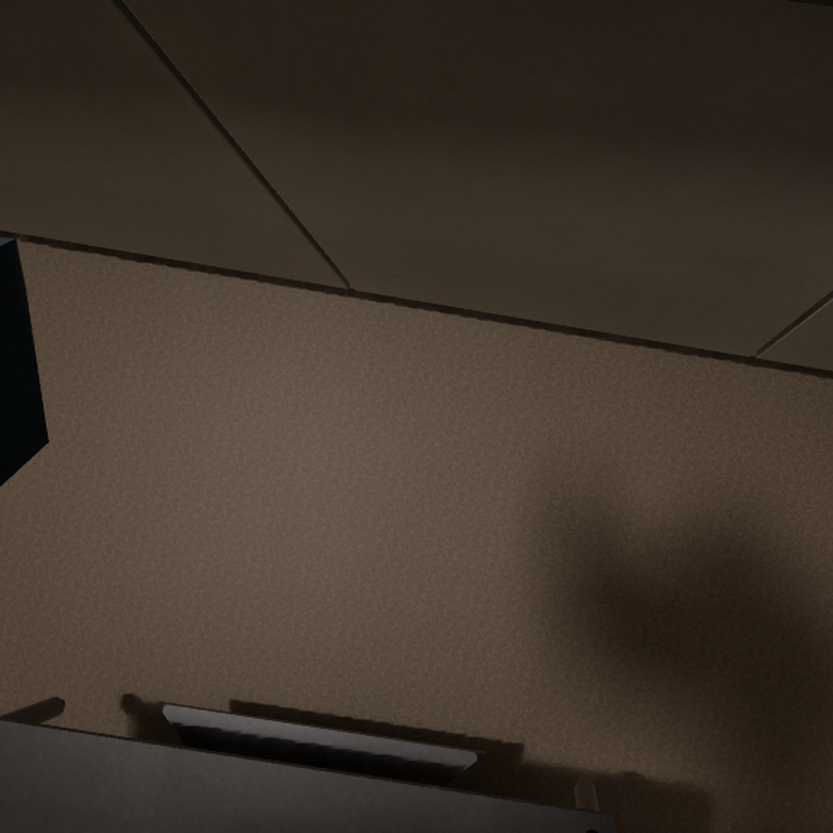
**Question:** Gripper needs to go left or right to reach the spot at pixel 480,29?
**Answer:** left

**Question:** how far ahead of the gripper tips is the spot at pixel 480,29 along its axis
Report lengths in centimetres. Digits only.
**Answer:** 39

